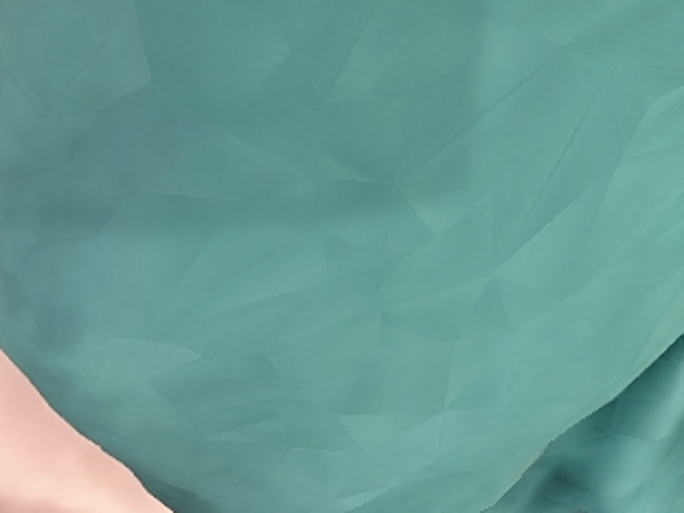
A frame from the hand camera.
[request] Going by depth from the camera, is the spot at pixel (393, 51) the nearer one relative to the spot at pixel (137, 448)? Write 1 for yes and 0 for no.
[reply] 1
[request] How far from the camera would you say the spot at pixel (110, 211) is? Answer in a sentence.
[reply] The spot at pixel (110, 211) is at a depth of 123 mm.
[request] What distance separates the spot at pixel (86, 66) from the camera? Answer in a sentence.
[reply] The depth of the spot at pixel (86, 66) is 112 mm.
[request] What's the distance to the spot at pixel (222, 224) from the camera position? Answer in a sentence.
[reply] Looking through the camera, the spot at pixel (222, 224) is about 129 mm away.
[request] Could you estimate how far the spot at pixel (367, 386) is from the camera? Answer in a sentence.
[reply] The spot at pixel (367, 386) appears at a camera distance of 158 mm.
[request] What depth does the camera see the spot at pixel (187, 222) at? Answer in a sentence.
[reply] The range from the camera to the spot at pixel (187, 222) is 127 mm.
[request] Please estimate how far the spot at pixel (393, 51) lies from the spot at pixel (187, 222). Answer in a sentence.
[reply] The estimated distance from the spot at pixel (187, 222) to the spot at pixel (393, 51) is 21 mm.
